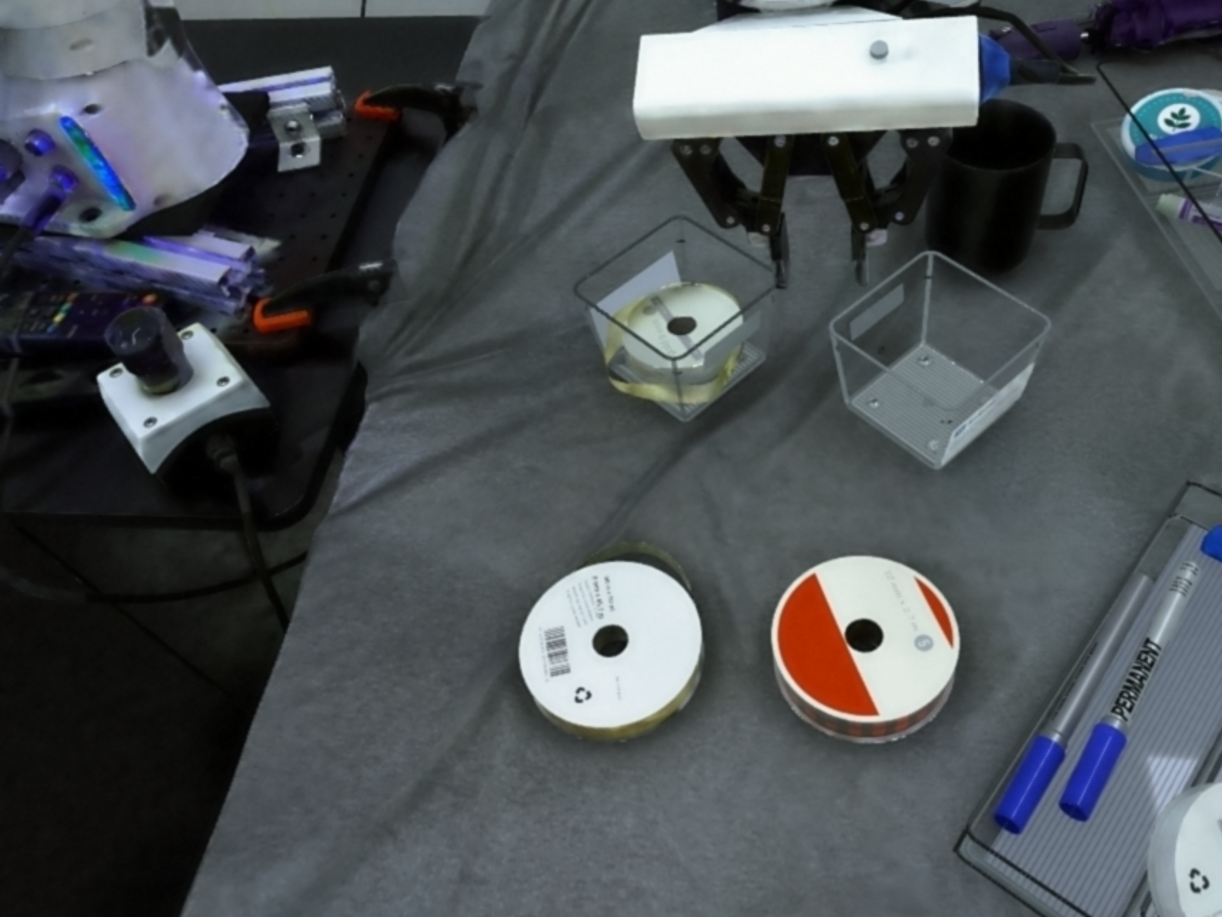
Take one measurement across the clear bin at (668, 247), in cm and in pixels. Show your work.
True size ≈ 11.6 cm
Edge pixels: (631, 244), (740, 380)
Size in the image = √((740 - 631)² + (380 - 244)²) = 174 px
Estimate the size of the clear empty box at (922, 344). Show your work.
True size ≈ 12.0 cm
Edge pixels: (860, 299), (1010, 408)
Size in the image = √((1010 - 860)² + (408 - 299)²) = 185 px
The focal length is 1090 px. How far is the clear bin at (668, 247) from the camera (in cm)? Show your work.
Distance = focal length × true size / size in the image = 1090 × 11.6 / 174 = 72.7 cm
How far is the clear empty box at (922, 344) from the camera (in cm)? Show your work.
Distance = focal length × true size / size in the image = 1090 × 12.0 / 185 = 70.7 cm
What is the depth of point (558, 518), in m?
0.678
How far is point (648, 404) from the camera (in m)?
0.734
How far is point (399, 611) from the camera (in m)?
0.642
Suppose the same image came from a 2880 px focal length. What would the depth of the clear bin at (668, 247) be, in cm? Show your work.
Distance = focal length × true size / size in the image = 2880 × 11.6 / 174 = 192.0 cm
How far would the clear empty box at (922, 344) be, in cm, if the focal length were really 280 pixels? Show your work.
Distance = focal length × true size / size in the image = 280 × 12.0 / 185 = 18.2 cm
